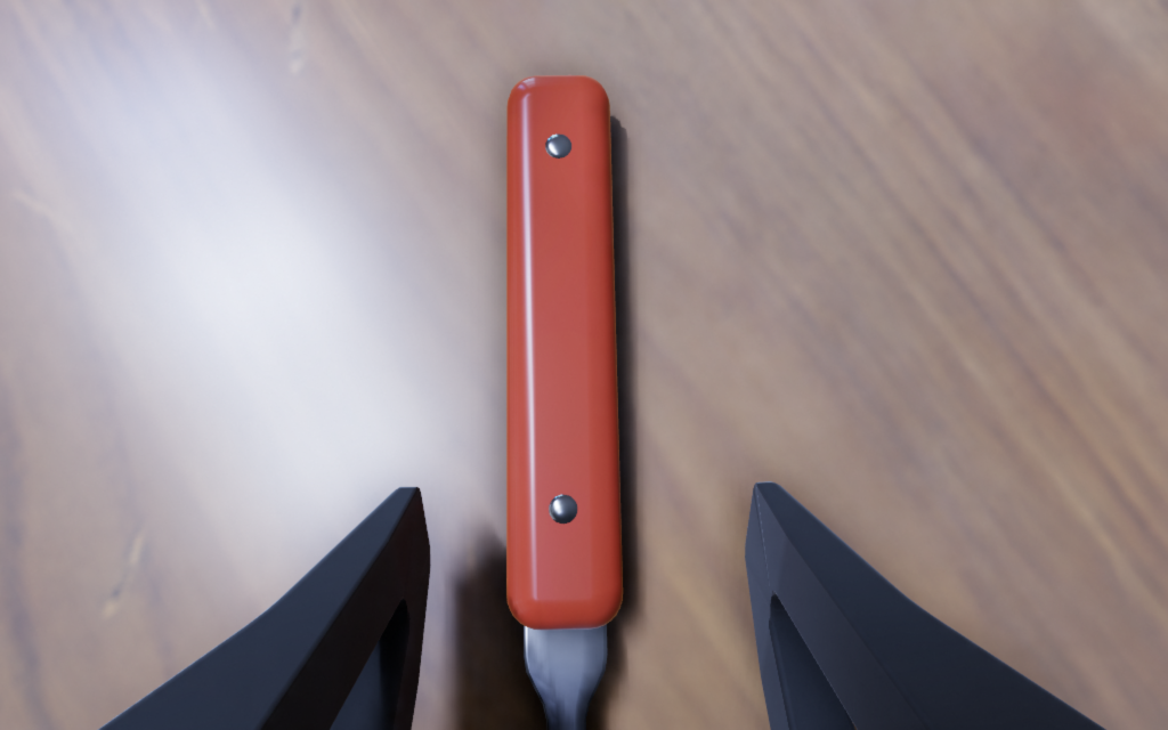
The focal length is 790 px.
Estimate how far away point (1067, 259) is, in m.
0.13
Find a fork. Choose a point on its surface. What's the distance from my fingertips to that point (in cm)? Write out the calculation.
Where the fingertips would meet: at (587, 518), depth ≈ 11.1 cm
Fork: at (541, 430), depth ≈ 11.7 cm
Forward = object depth − fingertip depth = 11.7 − 11.1 = 0.6 cm
Right of the fingertips ≈ -0.7 cm
Down from the fingertips ≈ -1.2 cm
Straight-line distance = √(forward² + right² + down²) = √(0.6² + (-0.7)² + (-1.2)²) = 1.5 cm
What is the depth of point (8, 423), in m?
0.13
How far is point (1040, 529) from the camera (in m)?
0.12
